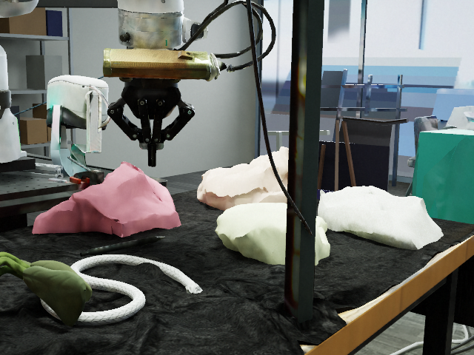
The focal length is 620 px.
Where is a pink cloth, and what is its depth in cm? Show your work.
Location: (144, 208)
Opposite edges: (40, 214), (168, 191)
Size in pixels = sqrt((168 - 40)**2 + (214 - 191)**2) = 130 px
Physical size ~ 22.5 cm
Distance from the camera = focal length * physical size / size in pixels = 620 * 22.5 / 130 = 107.3 cm
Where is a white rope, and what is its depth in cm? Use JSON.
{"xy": [128, 289], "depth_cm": 71.9}
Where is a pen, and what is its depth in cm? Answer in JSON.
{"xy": [112, 248], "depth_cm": 89.6}
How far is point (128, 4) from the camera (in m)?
0.807
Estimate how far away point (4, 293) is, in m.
0.728
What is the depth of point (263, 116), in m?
0.562
